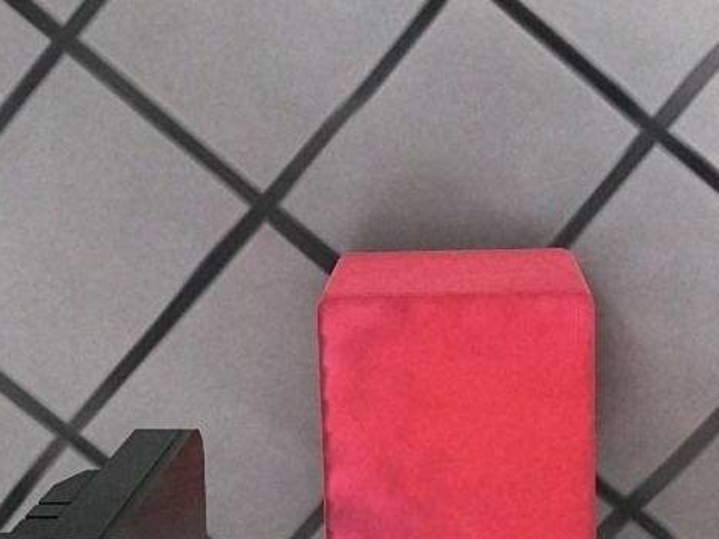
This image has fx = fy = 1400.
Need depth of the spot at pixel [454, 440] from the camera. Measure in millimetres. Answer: 182 mm
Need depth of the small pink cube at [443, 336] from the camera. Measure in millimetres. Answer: 179 mm
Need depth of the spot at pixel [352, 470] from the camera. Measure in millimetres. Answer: 183 mm
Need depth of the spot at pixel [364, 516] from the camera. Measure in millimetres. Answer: 184 mm
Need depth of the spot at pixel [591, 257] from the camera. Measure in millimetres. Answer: 213 mm
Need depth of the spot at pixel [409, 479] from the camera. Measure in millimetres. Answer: 183 mm
